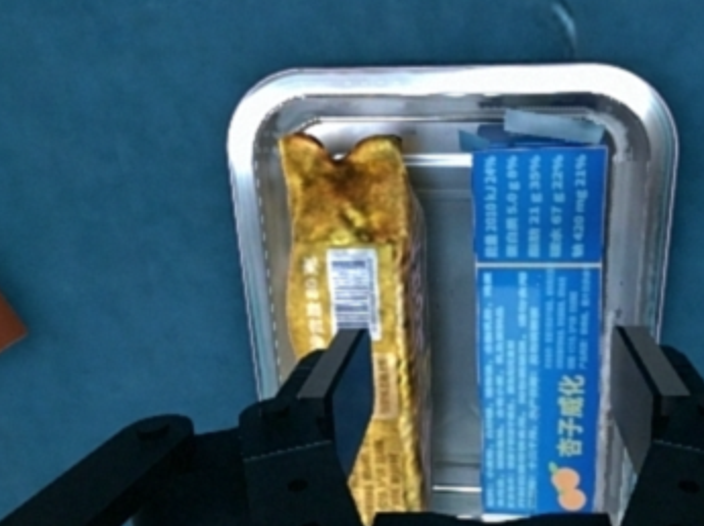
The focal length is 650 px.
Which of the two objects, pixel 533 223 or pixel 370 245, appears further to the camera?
pixel 370 245

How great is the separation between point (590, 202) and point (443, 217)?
0.270 ft

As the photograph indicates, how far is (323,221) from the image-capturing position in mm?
258

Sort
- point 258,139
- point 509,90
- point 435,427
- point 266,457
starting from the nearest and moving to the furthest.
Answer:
point 266,457, point 509,90, point 258,139, point 435,427

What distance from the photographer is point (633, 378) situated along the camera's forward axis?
122mm

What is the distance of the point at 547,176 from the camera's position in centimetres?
22.1

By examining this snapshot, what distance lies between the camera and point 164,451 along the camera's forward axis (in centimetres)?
10.6

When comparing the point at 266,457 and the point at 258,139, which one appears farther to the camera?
the point at 258,139

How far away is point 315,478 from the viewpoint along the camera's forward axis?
8.6 cm

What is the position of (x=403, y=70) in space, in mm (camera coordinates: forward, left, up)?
(258, -21, 77)

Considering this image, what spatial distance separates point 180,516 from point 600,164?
6.74 inches

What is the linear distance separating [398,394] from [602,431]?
113 mm

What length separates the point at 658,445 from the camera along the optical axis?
83 millimetres

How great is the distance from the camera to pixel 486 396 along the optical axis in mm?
258

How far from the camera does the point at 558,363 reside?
0.24 metres

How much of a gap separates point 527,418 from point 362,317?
79 millimetres

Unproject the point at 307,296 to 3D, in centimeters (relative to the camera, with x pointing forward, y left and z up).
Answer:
(26.2, 1.6, -1.3)
